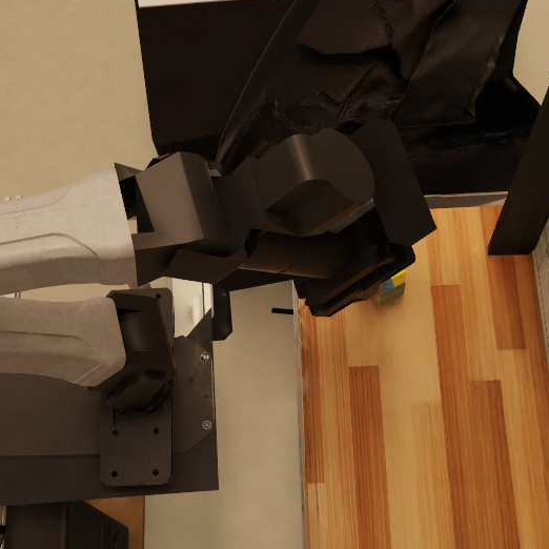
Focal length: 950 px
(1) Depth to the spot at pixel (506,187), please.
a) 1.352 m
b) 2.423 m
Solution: a) 1.352 m
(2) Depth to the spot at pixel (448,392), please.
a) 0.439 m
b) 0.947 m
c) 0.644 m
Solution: b) 0.947 m
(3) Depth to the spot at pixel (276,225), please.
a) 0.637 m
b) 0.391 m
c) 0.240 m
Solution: a) 0.637 m
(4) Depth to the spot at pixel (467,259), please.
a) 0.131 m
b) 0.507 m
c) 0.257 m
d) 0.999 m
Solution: d) 0.999 m
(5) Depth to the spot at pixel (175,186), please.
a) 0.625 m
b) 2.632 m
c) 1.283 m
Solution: a) 0.625 m
